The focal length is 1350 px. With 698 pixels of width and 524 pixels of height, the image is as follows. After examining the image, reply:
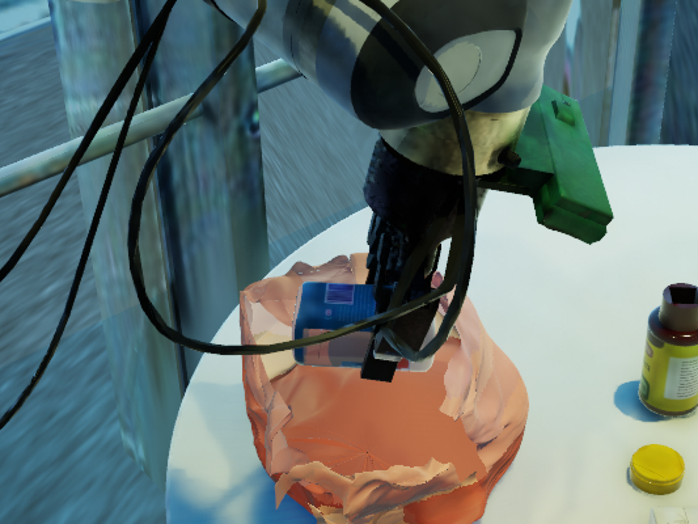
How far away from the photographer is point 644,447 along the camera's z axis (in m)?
1.032

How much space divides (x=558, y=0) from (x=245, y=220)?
119.1 centimetres

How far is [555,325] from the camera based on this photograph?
118.1 centimetres

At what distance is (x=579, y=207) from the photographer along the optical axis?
78.8cm

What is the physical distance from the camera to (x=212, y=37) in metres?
1.703

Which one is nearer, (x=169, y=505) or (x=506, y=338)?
(x=169, y=505)

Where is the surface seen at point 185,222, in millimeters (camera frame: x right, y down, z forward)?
(-242, -59, 1990)

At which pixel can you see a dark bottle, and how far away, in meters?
[671,328], 1.040 meters

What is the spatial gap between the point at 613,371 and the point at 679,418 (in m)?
0.073

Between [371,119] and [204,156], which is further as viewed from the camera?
[204,156]

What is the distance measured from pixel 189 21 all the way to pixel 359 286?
35.65 inches

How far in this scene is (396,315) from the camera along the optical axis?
2.276ft

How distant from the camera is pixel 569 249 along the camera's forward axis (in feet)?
4.178

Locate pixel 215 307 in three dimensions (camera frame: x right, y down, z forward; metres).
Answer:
(-0.200, 0.068, 2.023)

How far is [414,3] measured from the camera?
2.130 feet

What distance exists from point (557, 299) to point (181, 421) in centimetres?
35.7

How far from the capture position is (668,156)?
4.609 ft
